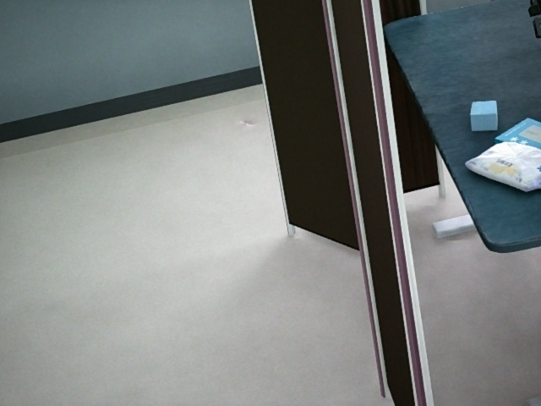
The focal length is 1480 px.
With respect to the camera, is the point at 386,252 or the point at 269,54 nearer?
the point at 386,252

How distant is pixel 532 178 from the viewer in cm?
389.1

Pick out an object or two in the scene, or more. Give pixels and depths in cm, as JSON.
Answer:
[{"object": "tissue packet", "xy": [501, 156], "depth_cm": 399.3}, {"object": "light blue cube", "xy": [479, 115], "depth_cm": 418.9}]

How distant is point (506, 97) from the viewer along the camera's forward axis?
4.356 m

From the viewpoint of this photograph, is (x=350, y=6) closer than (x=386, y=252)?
Yes

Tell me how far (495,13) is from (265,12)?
29.73 inches

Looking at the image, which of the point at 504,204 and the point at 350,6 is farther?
the point at 504,204

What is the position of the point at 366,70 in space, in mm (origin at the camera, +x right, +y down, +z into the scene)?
(217, -299, 3350)

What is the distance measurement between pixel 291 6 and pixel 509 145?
95.5 centimetres

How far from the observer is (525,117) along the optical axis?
4.244 meters

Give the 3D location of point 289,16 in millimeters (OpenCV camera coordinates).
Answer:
(60, -589, 4678)

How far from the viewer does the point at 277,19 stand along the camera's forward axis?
4.725 meters

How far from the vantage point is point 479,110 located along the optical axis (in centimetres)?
420.5

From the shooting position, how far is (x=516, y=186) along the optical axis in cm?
391.5

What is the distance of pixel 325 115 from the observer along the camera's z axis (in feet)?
15.701

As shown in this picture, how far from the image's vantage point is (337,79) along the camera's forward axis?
3.868 m

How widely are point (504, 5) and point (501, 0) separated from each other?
0.041 metres

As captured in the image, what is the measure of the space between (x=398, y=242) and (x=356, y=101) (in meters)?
0.404
